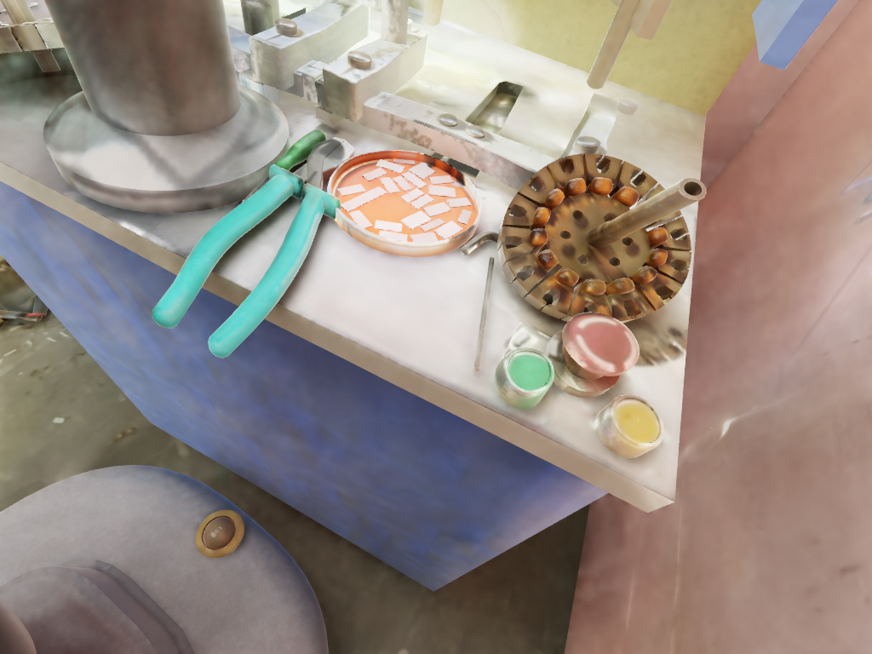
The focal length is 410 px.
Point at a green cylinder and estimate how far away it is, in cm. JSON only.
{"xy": [529, 380], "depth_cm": 21.1}
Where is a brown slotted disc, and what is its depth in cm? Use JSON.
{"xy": [561, 207], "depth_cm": 25.9}
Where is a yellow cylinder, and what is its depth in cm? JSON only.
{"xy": [636, 429], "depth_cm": 20.5}
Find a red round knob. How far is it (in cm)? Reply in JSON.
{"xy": [608, 349], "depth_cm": 21.3}
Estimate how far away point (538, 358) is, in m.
0.220
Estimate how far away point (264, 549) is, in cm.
60.2
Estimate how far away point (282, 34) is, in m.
0.321
